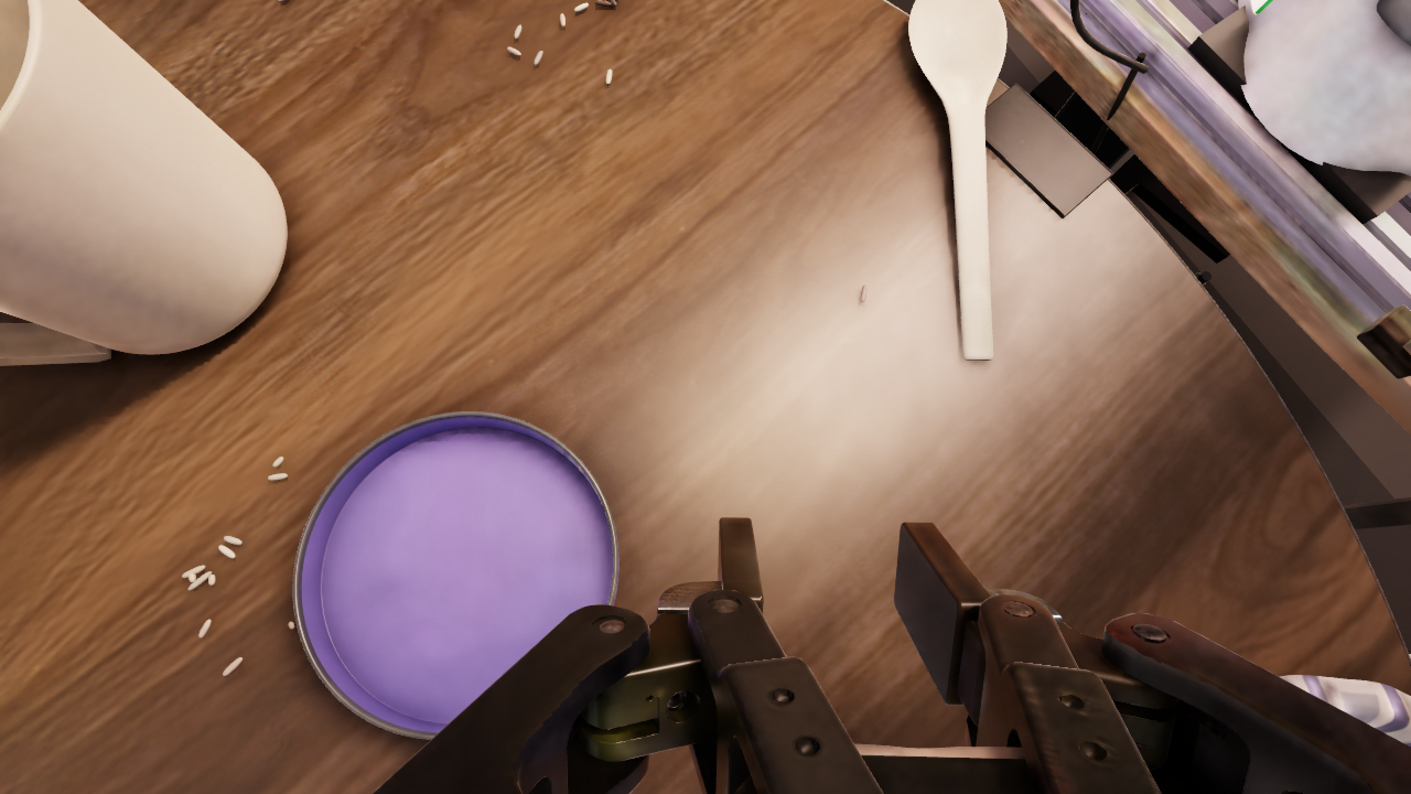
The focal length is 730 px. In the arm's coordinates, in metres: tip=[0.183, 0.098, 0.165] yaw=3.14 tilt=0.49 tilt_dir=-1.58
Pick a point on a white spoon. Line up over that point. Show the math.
White spoon: at (976, 40)
Where the gripper would land: (786, 563)
Gap right in the picture: about 0.074 m
Gap up in the picture: about 0.195 m
Picture right, in the arm's axes = (cos(yaw), sin(yaw)) = (cos(3.14), sin(3.14)) = (-1.000, 0.002)
Picture up, in the arm's axes = (-sin(yaw), cos(yaw)) = (-0.002, -1.000)
Move = gap right * picture right + gap up * picture up = 0.074 * (-1.000, 0.002) + 0.195 * (-0.002, -1.000) = (-0.074, -0.195) m
Goal = tip + move = (0.183, 0.098) + (-0.074, -0.195) = (0.109, -0.097) m
Distance to move = sqrt((-0.074)^2 + (-0.195)^2) = 0.209 m
Lined up to begin with (within 0.02 m)? 0.209 >= 0.02, so no
